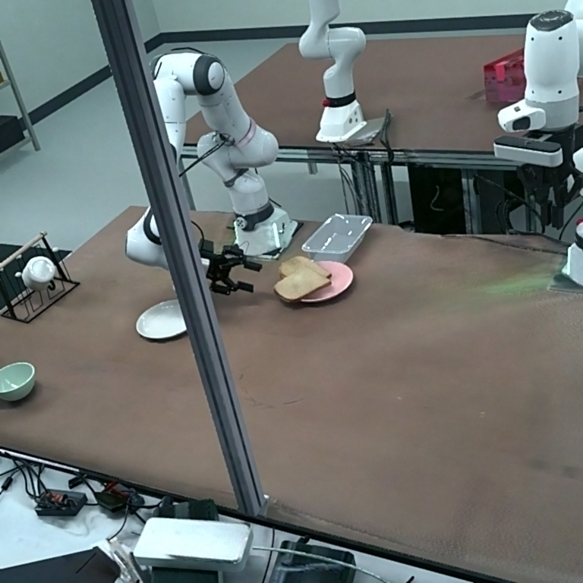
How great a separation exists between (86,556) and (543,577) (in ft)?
2.95

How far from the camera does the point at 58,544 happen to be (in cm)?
177.6

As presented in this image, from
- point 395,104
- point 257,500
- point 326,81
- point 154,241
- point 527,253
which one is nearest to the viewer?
point 257,500

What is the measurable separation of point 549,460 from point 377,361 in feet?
1.68

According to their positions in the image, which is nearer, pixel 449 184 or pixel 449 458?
pixel 449 458

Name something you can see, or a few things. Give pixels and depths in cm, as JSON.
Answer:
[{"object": "cup rack", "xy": [56, 250], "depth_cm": 257.9}, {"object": "clear plastic container", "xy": [332, 233], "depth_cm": 252.1}, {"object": "green bowl", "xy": [12, 380], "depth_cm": 226.3}, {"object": "white rectangular box", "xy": [230, 542], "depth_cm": 158.7}, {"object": "clear plastic box", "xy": [324, 255], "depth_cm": 246.7}, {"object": "white mug", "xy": [35, 279], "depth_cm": 251.5}]

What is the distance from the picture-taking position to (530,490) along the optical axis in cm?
164.8

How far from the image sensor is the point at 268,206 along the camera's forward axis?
8.492 ft

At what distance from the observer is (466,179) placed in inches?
124.41

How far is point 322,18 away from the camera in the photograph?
3096 millimetres

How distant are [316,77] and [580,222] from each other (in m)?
2.04

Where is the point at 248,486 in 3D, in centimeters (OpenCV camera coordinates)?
(-8.5, 38.8, 167.5)

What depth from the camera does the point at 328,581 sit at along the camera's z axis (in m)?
1.52

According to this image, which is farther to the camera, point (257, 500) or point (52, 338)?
point (52, 338)

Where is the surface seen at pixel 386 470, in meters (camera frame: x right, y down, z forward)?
(0.198, 0.375, 1.764)

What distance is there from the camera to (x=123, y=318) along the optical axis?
97.11 inches

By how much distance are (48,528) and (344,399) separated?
716 mm

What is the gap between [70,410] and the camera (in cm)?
214.1
